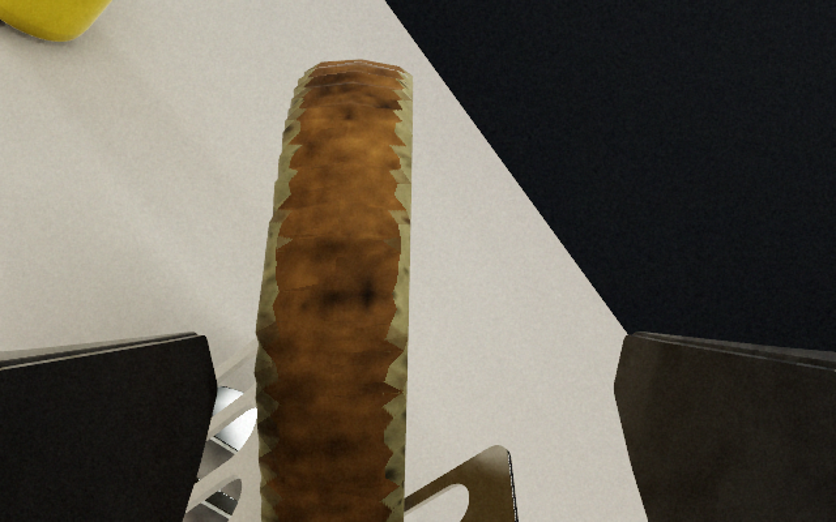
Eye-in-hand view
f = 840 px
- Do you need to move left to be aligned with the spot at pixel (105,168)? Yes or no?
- Yes
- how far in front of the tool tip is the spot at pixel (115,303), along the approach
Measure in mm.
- 80 millimeters
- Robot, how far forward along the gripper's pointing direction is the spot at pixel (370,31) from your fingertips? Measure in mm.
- 405 millimeters
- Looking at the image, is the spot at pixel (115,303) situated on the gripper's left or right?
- Left
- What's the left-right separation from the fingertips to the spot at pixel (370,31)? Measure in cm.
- Left 2.9 centimeters
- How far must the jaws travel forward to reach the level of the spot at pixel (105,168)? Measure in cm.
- 12.6 centimeters
